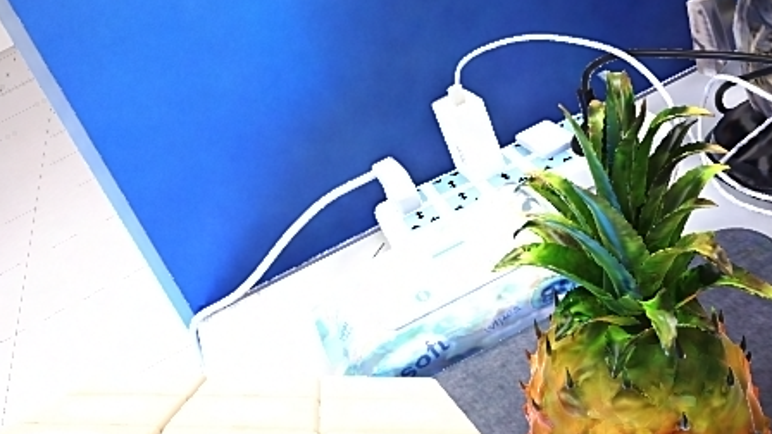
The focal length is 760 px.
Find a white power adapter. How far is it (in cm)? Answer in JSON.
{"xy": [459, 107], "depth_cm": 64.9}
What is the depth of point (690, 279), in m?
0.30
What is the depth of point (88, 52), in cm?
62.3
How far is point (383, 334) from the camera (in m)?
0.53
